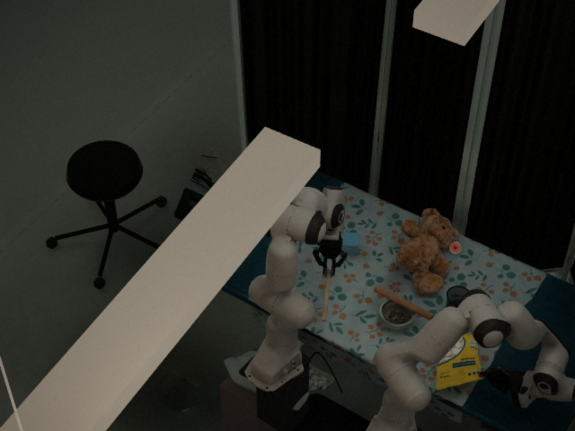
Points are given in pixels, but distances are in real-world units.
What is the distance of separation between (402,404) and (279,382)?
59.5 centimetres

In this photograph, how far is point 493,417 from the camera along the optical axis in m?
4.284

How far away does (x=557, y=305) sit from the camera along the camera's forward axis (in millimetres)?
4610

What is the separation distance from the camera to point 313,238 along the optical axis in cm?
395.4

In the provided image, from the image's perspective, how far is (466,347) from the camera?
4389 mm

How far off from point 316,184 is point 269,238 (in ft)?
1.146

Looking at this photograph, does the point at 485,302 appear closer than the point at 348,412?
Yes

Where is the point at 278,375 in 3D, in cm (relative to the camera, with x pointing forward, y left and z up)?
(434.6, 3.0, -56.8)

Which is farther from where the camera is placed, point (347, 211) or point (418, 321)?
point (347, 211)

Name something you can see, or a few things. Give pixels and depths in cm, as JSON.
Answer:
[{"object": "thick brown wooden rod", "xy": [413, 308], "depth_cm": 449.6}, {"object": "brown teddy bear", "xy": [425, 236], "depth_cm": 471.5}, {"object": "silver metal bowl", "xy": [392, 307], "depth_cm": 457.6}]

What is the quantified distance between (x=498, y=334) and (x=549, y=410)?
63.8cm

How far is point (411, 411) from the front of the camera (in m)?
3.931

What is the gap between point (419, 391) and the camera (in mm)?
3891

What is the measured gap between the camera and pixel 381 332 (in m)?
4.528

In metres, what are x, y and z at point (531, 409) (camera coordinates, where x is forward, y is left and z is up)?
(4.303, -0.855, -0.682)

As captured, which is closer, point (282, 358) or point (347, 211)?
point (282, 358)

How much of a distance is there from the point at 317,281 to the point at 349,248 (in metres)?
0.186

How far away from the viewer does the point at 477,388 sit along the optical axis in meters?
4.364
